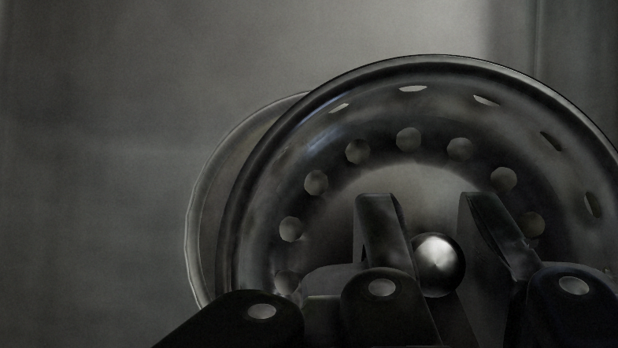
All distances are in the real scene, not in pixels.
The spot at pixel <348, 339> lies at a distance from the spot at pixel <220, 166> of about 22.4 cm.
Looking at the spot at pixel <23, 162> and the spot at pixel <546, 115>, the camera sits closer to the spot at pixel <546, 115>.
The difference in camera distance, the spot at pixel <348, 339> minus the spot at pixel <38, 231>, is -21.1 cm.
